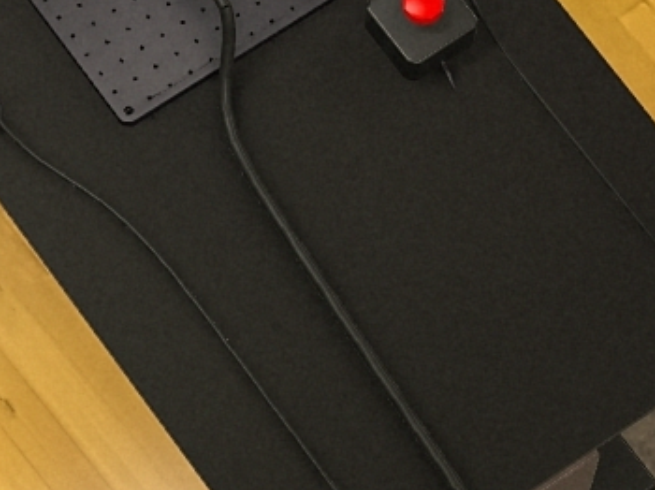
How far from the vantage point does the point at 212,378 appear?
433.6 cm

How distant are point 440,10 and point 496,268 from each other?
268 mm

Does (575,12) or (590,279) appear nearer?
(590,279)

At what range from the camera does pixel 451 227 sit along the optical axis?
173.53 inches

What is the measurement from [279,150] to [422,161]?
0.145 metres

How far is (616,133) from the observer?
4454mm

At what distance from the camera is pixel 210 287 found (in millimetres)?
4373

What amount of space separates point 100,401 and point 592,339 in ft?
3.130

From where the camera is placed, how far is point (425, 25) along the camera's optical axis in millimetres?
4443

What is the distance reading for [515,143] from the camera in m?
4.446

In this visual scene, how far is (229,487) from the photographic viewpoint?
4.293 m

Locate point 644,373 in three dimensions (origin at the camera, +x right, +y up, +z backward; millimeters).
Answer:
(315, -127, -4355)

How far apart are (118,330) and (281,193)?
22.1cm

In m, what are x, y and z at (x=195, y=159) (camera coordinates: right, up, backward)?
(-0.134, 0.086, -4.425)

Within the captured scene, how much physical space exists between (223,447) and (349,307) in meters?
0.195

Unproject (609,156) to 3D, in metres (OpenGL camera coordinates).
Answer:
(0.286, 0.090, -4.444)

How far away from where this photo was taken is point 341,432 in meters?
4.319

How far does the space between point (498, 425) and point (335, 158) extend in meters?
0.329

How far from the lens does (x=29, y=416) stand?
5143 mm
